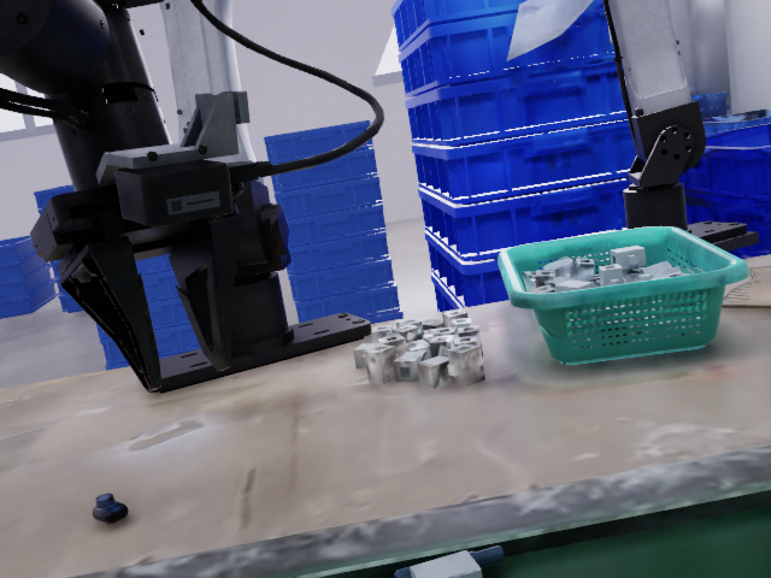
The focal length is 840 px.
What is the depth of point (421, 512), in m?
0.394
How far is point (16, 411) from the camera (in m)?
0.689
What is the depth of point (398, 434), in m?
0.504
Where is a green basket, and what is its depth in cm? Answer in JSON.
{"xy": [680, 241], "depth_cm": 67.8}
